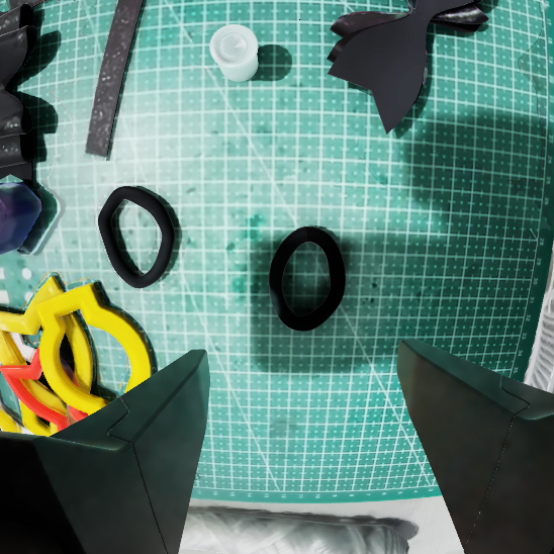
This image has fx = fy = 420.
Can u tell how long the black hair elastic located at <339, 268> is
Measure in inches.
2 in.
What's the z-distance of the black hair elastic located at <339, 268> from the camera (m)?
0.18 m.
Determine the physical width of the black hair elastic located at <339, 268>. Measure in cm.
3 cm.
